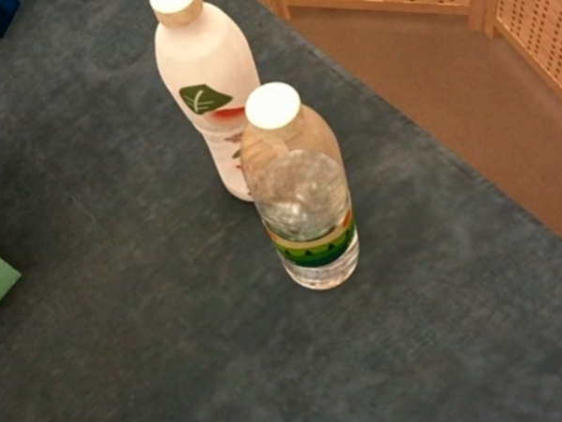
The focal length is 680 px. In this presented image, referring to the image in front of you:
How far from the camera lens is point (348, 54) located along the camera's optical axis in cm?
158.9

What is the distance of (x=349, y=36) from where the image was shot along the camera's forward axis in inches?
63.42

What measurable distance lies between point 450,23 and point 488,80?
18.4 centimetres

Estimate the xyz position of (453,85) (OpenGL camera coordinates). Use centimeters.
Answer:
(38.4, 28.0, -149.8)

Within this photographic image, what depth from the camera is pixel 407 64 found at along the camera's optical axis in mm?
1545

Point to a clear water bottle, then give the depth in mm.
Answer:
(282, 184), 395 mm

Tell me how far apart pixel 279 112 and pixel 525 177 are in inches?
44.18

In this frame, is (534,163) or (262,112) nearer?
(262,112)

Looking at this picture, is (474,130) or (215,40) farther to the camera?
(474,130)

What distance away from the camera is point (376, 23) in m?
1.612

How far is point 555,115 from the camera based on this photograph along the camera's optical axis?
1.419 metres

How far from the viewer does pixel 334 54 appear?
1596 millimetres

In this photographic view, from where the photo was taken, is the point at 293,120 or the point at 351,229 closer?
the point at 293,120

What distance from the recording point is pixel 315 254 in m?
0.484

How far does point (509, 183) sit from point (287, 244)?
3.327ft

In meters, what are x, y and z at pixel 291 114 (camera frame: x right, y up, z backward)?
(0.006, 0.052, -0.365)

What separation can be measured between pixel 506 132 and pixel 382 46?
1.186 ft

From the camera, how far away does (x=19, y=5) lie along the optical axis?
78.1 centimetres
